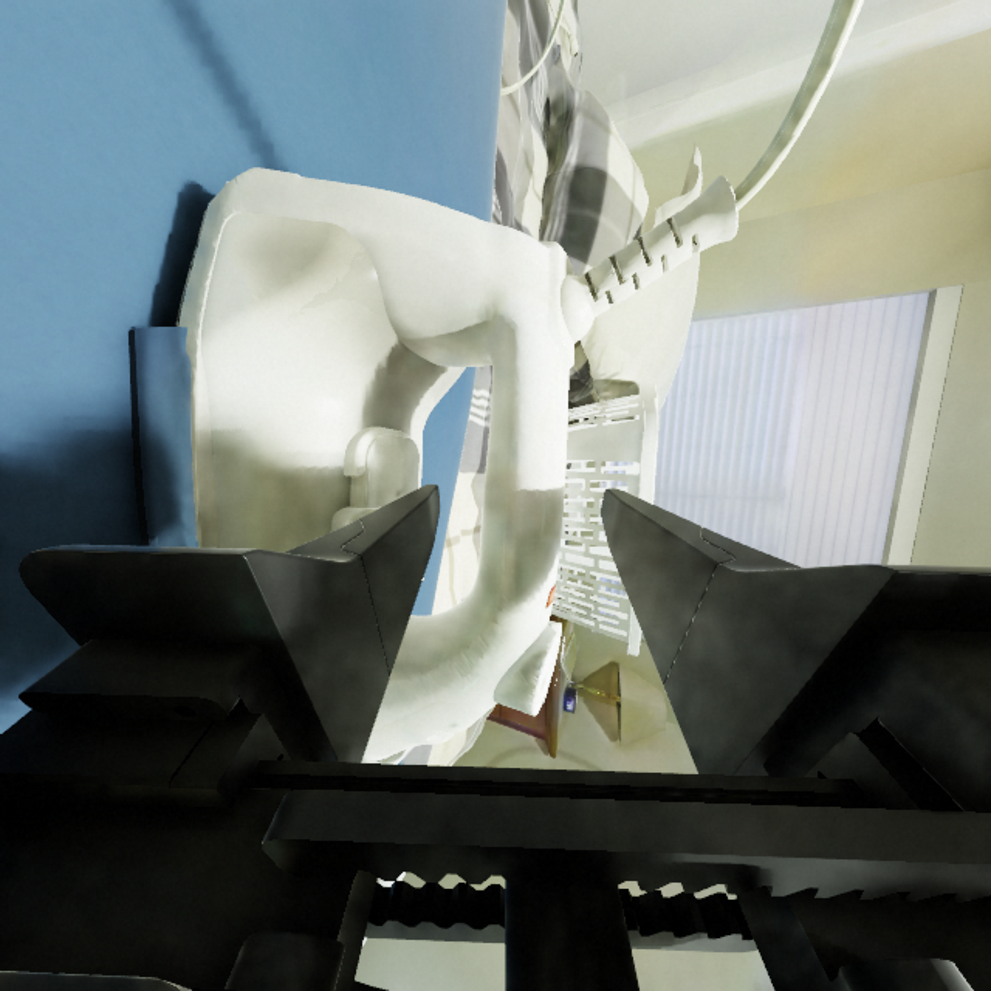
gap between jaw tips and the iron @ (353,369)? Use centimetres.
Roughly 7.5 centimetres.
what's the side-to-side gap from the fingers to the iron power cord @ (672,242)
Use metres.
0.038 metres to the right, roughly.
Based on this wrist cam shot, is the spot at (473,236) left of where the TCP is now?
Yes.
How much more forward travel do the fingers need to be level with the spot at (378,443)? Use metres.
0.019 metres more.
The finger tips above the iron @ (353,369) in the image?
No.
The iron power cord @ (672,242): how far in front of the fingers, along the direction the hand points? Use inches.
0.4 inches in the pointing direction.
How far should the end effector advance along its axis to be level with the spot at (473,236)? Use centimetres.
Something like 1.6 centimetres.
